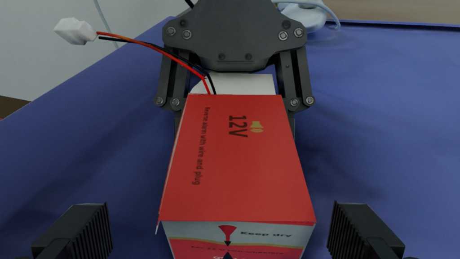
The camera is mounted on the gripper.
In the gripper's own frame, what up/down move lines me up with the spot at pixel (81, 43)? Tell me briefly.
It's 0.053 m up in the gripper's frame.
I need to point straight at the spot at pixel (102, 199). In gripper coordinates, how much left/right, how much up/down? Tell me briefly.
Move 0.072 m to the left and 0.034 m down.
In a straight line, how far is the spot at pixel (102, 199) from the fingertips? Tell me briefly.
Looks like 0.101 m.
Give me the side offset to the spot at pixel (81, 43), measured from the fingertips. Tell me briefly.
Looks like 0.083 m to the left.
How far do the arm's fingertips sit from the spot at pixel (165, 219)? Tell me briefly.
approx 0.021 m
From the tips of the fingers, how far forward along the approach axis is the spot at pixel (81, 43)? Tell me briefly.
Still 0.087 m.
